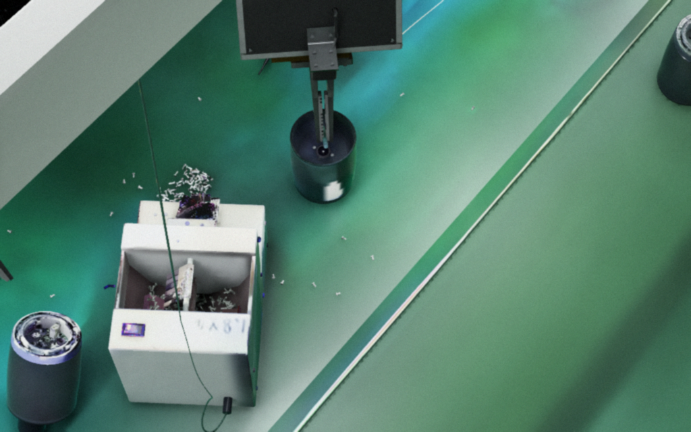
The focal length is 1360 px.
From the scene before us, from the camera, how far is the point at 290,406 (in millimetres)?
1378

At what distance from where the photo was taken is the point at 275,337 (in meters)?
1.412

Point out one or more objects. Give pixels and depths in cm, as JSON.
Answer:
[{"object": "dark cord", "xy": [150, 136], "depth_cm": 79.6}, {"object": "dark grey cylinder", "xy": [36, 335], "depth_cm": 132.1}]

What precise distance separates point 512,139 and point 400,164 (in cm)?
13.0

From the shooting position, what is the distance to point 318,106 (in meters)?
1.389

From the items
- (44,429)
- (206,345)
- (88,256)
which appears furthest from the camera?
(88,256)

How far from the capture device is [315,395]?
1383 mm

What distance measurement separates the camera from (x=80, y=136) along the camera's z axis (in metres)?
1.519

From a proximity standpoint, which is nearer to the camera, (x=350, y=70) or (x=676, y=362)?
(x=676, y=362)

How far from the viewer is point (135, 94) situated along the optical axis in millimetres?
1544

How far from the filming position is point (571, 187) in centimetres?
150.4

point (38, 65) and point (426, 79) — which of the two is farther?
point (426, 79)

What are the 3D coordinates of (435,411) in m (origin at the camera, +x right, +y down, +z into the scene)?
(0.092, 0.199, 1.385)

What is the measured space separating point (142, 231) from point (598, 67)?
0.587m

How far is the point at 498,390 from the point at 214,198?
351 mm

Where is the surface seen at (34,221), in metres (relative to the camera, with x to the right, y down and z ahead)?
(-0.337, 0.005, 1.470)

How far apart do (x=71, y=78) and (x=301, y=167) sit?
2.832 feet

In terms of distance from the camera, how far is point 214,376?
1.294 m
